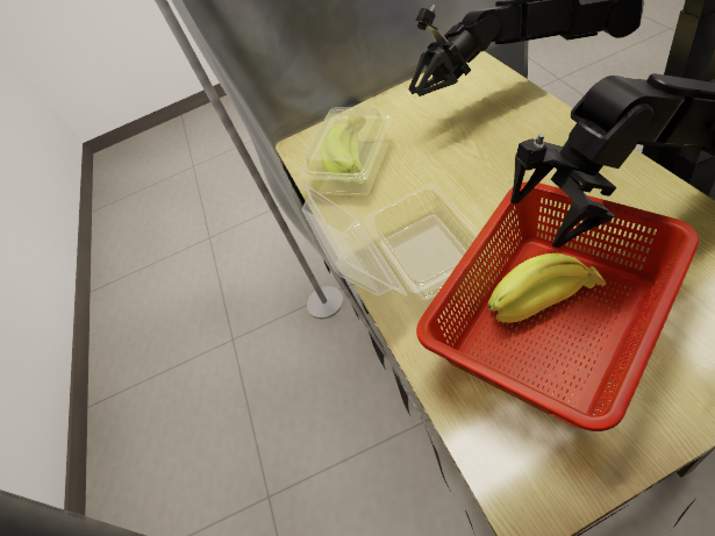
### How far from the camera would you say the red plastic basket at pixel (670, 237) is?
27 inches

### How far from the camera would you say the spot at pixel (327, 355) is?
66 inches

### How far from the camera would you say the clear plastic clamshell container at pixel (334, 156) is?
38 inches

### How far from the camera would you say the spot at pixel (310, 112) is?
47 inches

